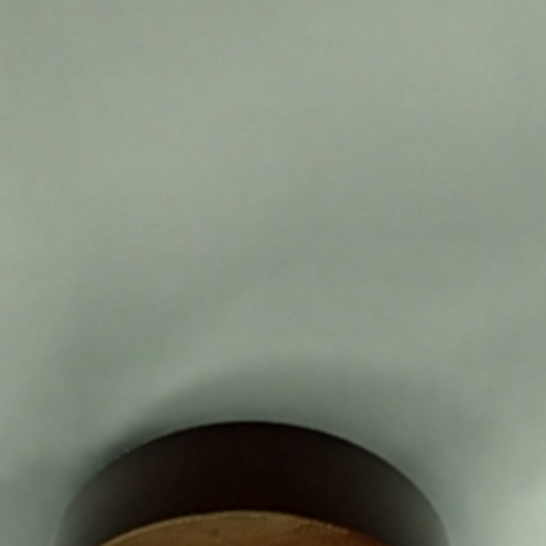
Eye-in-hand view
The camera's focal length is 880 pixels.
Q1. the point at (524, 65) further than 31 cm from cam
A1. No.

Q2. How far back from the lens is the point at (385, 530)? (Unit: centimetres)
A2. Roughly 13.8 cm.

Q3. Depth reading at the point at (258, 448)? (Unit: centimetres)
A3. Estimated at 14.6 cm.

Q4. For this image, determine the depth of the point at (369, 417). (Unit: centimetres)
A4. Estimated at 15.6 cm.

